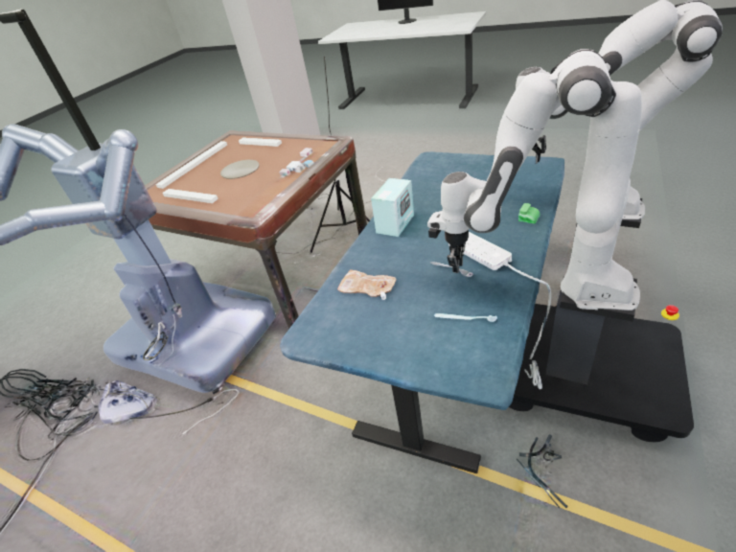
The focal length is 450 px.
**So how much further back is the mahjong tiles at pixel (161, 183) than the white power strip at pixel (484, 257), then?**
88 centimetres

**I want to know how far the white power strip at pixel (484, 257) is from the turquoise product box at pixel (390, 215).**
41 centimetres

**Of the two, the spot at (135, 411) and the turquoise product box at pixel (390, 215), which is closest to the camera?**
the turquoise product box at pixel (390, 215)

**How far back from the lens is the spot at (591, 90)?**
97 centimetres

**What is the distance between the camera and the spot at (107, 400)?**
227 centimetres

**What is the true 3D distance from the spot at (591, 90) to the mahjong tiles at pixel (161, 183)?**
223 centimetres

